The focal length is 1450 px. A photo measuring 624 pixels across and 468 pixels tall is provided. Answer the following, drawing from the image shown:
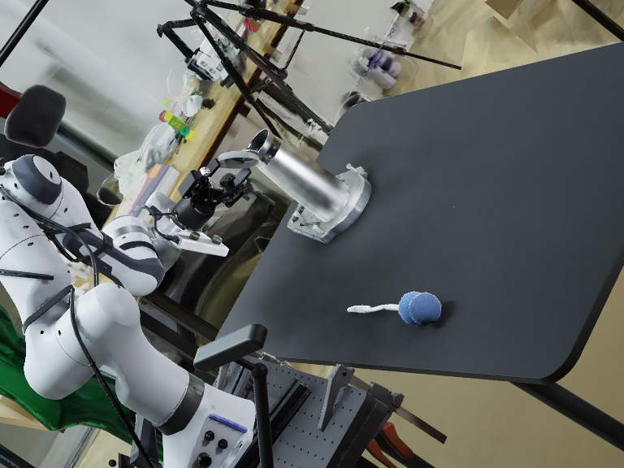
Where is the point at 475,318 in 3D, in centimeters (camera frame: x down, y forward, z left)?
(14.5, 246.6, -27.9)

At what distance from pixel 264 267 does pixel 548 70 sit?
0.885 meters

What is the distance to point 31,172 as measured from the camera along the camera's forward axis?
2.601m

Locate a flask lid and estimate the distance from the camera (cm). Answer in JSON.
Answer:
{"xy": [231, 158], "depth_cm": 290.6}

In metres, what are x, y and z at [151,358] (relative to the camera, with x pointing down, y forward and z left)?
(0.217, 2.515, 0.279)

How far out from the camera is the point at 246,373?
9.029ft

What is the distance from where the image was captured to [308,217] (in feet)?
10.633

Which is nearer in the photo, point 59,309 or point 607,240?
point 607,240

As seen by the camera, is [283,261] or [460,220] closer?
[460,220]

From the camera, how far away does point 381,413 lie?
93.69 inches

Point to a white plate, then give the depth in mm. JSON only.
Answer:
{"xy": [358, 189], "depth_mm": 3112}

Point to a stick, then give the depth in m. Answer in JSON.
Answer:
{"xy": [422, 305], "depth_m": 2.531}

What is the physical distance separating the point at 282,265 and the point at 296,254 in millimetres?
49

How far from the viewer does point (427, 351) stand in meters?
2.531

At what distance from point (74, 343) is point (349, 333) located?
595 mm

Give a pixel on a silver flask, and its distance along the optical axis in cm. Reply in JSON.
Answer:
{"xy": [292, 175], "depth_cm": 306.9}

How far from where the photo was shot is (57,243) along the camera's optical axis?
2.798 metres

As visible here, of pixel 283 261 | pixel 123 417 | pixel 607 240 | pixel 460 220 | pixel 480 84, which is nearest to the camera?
pixel 607 240

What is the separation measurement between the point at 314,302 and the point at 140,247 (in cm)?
37.8

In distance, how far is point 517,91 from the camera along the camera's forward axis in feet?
9.301

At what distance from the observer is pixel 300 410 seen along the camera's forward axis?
100.19 inches
